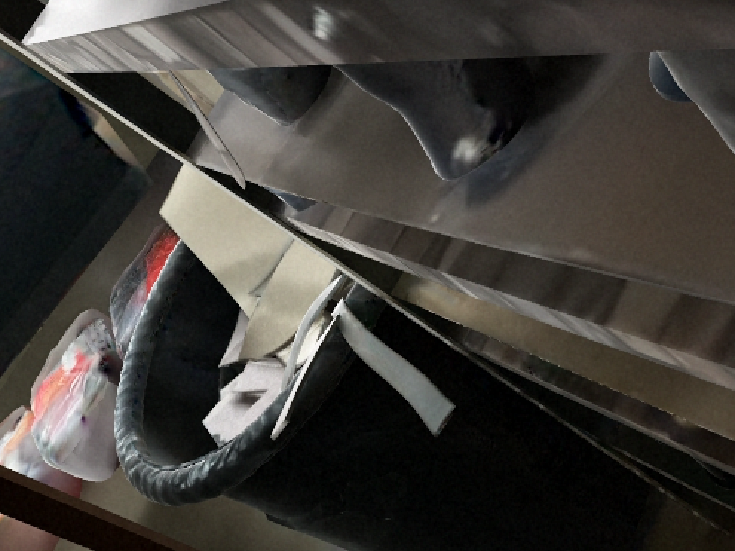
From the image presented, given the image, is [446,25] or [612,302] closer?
[446,25]

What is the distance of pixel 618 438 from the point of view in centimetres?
94.1

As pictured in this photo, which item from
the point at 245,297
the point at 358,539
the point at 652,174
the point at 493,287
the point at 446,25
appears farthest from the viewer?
the point at 245,297

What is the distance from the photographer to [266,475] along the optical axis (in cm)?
91.2

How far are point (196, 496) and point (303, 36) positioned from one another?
27.78 inches

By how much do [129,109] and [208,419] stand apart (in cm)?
52.9

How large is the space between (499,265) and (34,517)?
1.236m

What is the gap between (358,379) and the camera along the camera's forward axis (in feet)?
2.833

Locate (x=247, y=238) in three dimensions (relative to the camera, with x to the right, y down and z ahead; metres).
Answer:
(-0.165, -0.051, 1.205)

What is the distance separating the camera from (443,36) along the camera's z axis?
7.94 inches

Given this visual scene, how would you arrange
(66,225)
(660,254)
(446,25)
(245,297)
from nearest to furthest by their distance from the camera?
1. (446,25)
2. (660,254)
3. (245,297)
4. (66,225)

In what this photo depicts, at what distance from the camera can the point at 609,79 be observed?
1.163ft

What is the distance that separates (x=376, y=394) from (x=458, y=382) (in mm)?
103

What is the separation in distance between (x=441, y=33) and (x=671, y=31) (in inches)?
2.56

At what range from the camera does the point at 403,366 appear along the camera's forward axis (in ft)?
2.443

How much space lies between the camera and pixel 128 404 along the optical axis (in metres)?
1.112

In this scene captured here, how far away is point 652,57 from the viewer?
0.322 meters

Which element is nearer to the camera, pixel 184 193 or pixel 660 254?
pixel 660 254

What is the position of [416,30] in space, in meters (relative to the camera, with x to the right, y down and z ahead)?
(0.012, -0.058, 0.207)

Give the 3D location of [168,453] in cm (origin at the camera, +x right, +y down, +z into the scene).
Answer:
(-24.4, 21.9, 108.0)

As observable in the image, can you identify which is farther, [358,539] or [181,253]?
[181,253]

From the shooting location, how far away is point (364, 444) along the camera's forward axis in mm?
903

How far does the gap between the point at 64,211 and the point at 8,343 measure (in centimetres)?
36.6
